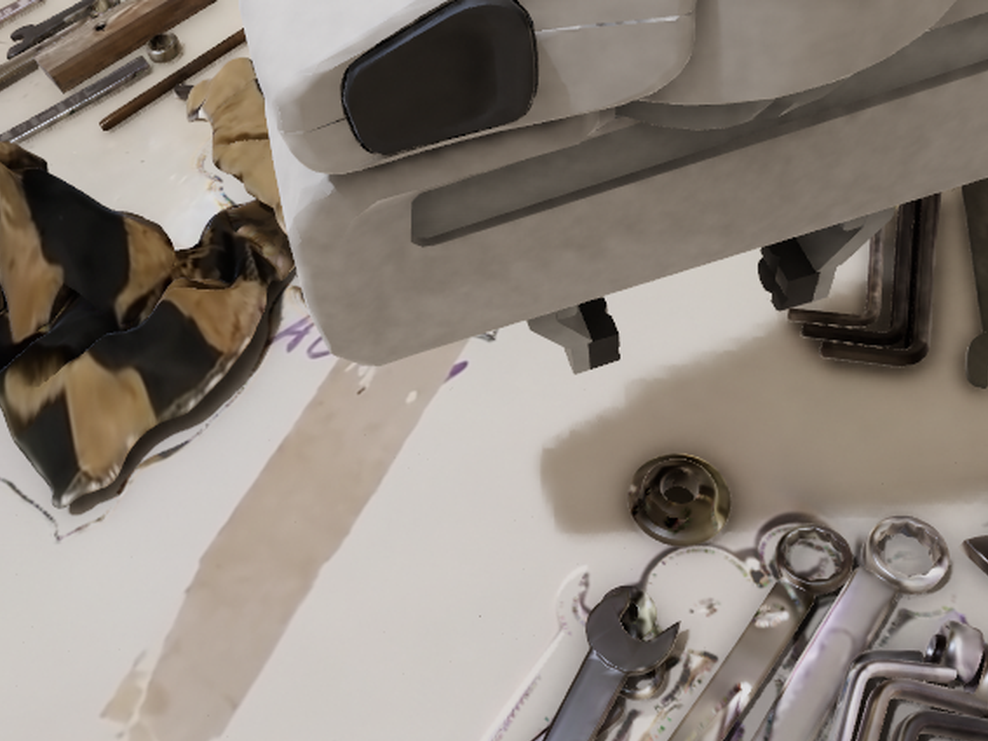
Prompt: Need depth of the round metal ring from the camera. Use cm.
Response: 32.2 cm

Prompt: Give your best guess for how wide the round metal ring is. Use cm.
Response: 3.9 cm

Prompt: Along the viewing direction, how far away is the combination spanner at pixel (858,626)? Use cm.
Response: 29.3 cm

